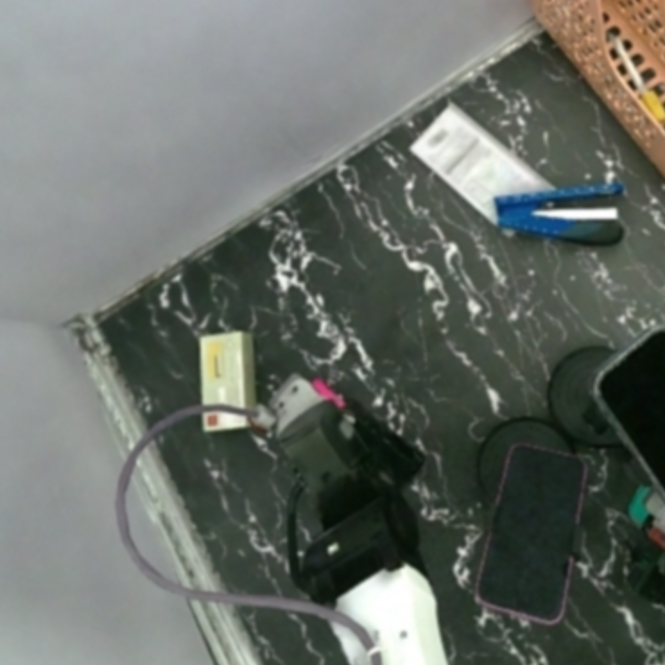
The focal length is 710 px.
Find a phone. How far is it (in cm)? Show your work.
Position in the image: (544, 544)
Opposite edges: (515, 616), (554, 451)
Apparent span = √((554 - 515)² + (616 - 451)²) = 170 px
True span ≈ 14.6 cm
Distance from the camera = focal length · true span / apparent span = 710 · 14.6 / 170 = 61.0 cm
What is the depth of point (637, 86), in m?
0.868
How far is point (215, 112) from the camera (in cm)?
71.8
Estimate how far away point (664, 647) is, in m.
0.744
